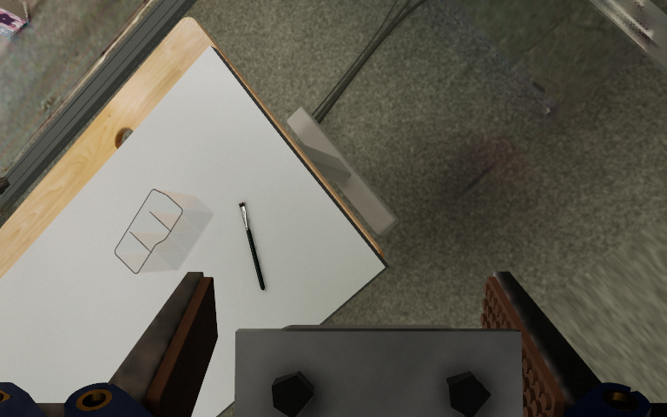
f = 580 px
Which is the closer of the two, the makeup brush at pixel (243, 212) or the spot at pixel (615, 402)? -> The spot at pixel (615, 402).
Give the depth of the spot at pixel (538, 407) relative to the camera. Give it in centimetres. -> Around 12.0 cm.
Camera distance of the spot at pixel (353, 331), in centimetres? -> Around 5.5 cm.
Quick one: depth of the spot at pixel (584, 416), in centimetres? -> Around 10.0 cm.
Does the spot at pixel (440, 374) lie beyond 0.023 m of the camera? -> Yes.
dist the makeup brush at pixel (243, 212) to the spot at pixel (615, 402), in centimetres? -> Around 87.2 cm.
